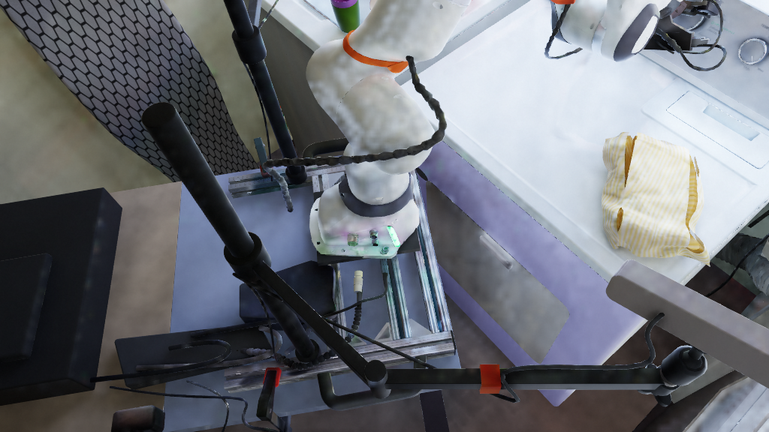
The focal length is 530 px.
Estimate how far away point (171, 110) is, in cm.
44.8
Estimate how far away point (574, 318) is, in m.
1.20
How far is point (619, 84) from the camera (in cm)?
121.6
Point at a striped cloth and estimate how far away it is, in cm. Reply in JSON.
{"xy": [633, 203], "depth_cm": 98.8}
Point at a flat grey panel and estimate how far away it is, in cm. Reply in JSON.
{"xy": [499, 290], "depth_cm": 147.7}
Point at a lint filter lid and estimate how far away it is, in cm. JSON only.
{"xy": [746, 136], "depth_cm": 112.9}
